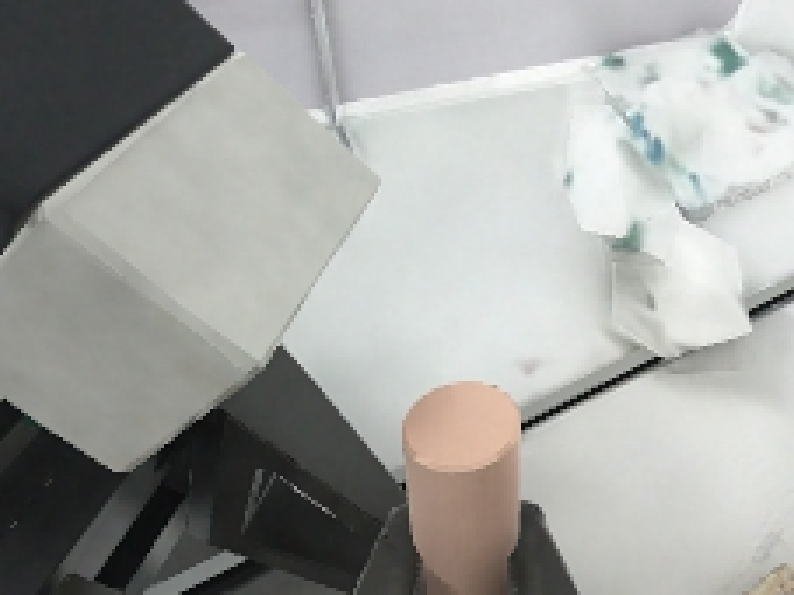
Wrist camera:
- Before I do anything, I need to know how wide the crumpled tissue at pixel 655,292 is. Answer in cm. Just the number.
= 4.1
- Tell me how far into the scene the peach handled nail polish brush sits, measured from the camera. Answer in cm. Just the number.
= 7.3
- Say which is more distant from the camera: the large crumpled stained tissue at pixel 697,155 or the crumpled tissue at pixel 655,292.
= large crumpled stained tissue
